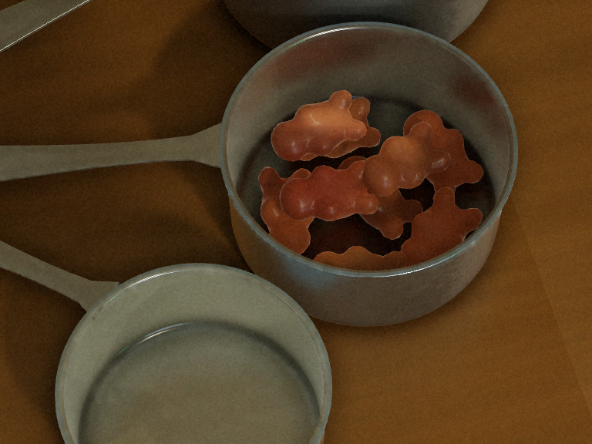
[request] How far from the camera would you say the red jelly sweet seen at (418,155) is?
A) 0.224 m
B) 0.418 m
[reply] B
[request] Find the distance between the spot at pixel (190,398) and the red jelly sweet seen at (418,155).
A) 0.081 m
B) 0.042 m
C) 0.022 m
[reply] A
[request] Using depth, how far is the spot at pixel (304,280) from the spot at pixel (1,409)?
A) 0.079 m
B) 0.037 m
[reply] A
